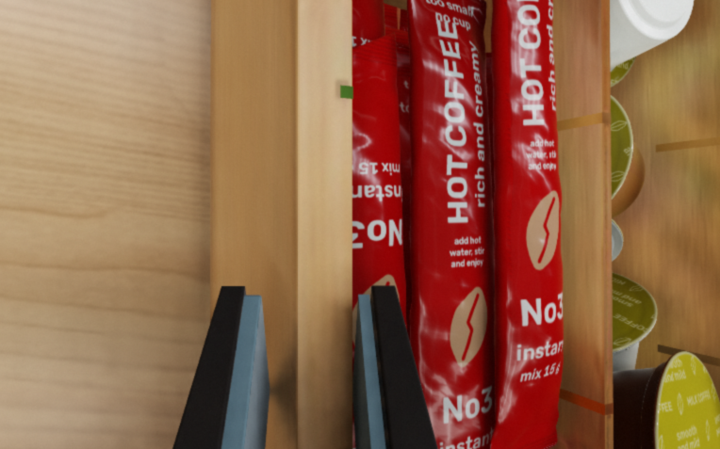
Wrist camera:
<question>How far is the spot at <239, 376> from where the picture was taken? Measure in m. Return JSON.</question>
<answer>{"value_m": 0.081}</answer>
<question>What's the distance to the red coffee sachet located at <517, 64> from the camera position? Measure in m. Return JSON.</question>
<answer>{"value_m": 0.128}</answer>
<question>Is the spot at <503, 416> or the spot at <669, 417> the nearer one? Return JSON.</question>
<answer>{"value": "spot at <503, 416>"}</answer>
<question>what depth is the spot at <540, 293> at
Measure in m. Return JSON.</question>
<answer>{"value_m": 0.128}</answer>
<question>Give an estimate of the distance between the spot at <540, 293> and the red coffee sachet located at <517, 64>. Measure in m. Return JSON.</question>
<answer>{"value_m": 0.053}</answer>
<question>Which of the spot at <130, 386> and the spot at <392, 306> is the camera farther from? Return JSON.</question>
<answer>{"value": "spot at <130, 386>"}</answer>
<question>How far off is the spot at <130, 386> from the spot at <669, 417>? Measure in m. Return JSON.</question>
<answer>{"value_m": 0.150}</answer>
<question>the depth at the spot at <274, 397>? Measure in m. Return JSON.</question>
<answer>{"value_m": 0.110}</answer>
